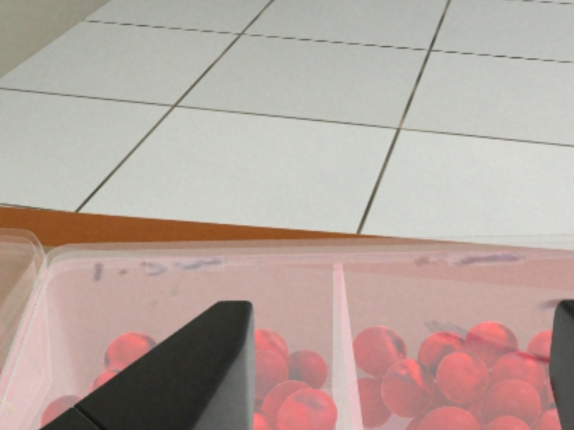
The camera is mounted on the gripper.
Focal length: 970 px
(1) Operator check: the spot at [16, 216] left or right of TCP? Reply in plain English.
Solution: For alignment with the spot at [16, 216], the direction of travel is left.
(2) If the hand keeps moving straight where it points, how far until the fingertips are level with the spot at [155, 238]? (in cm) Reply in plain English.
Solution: Counting only the direction the gripper points, the spot at [155, 238] is ahead of the jaw tips by 18.8 centimetres.
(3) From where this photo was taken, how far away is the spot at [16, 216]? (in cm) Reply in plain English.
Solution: The spot at [16, 216] appears at a camera distance of 32.3 centimetres.
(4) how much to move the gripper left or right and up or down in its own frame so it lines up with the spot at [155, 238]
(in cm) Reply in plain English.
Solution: To center the spot at [155, 238] on the tool axis, the gripper moves 6.0 centimetres left and 6.4 centimetres down.
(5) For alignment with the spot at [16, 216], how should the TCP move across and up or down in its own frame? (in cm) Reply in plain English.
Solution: The sideways and vertical offset from the gripper's axis to the spot at [16, 216] is 10.8 centimetres left and 6.1 centimetres down.
